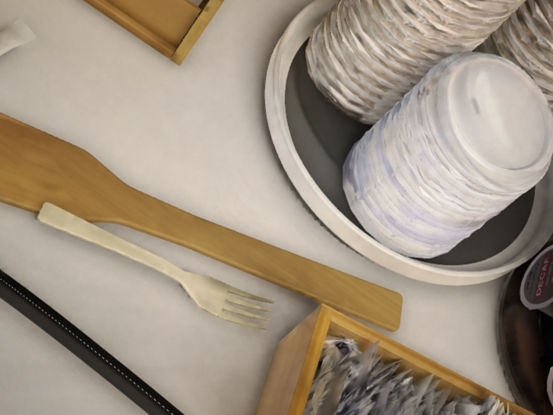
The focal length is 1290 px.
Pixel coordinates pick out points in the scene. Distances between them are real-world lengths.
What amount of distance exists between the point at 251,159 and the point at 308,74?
0.081 metres

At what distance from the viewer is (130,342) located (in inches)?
29.05

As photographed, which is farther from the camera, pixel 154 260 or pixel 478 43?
pixel 478 43

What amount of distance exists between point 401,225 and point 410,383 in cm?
11.8

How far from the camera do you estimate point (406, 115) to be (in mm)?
789

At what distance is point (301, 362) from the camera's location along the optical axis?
71.0cm

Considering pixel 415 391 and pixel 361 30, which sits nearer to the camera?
pixel 415 391

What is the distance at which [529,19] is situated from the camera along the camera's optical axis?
815mm

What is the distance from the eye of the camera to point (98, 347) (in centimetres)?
69.7

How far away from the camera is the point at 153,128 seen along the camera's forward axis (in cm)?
81.7

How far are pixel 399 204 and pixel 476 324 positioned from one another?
11.0cm

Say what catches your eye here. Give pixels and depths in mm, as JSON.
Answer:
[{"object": "white lid", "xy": [509, 142], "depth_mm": 780}, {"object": "fork", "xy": [213, 300], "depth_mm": 772}, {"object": "wooden utensil", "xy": [39, 159], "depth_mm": 762}]

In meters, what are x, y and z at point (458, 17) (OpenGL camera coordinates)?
(0.110, 0.115, -0.780)

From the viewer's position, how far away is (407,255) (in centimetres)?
83.9

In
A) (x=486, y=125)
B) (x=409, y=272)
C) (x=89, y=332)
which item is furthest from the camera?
(x=409, y=272)

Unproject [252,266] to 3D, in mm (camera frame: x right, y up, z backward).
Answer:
(-15, -36, -793)

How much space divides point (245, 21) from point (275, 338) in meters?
0.238

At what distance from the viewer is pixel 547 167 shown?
2.607 ft
